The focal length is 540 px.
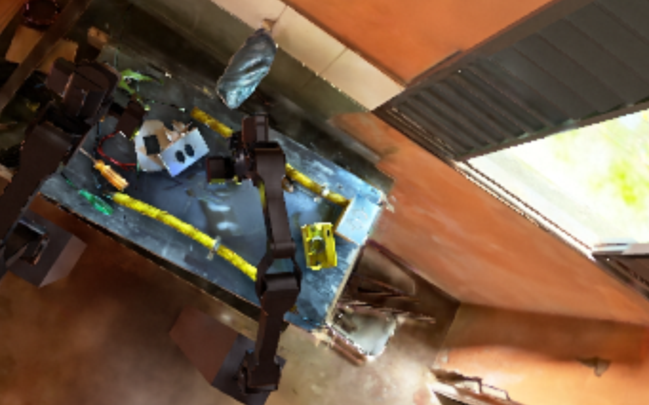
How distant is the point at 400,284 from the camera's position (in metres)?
2.401

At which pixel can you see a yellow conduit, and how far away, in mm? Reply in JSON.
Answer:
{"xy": [200, 236], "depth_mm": 1263}

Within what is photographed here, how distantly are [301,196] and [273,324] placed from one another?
40.3cm

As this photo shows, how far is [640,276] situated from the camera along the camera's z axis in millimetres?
1612

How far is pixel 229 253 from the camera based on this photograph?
1.288m

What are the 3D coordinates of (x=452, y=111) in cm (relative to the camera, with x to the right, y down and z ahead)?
(27.2, -20.5, 127.1)

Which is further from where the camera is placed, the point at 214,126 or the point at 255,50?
the point at 214,126

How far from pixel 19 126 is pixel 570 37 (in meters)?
1.163

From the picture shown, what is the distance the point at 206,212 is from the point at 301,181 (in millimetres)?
254

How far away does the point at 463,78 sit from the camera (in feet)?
3.765

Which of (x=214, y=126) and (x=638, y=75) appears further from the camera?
(x=214, y=126)

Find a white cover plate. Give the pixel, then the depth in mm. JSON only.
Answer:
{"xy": [155, 166], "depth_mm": 1249}

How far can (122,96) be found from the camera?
4.094 feet

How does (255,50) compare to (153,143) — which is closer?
(255,50)

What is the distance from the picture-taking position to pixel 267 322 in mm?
1088

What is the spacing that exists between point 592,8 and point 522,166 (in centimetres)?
70.0

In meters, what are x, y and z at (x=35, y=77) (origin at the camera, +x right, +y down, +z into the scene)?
(-0.719, -0.313, 1.238)

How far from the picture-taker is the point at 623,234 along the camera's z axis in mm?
1631

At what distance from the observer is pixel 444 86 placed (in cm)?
119.9
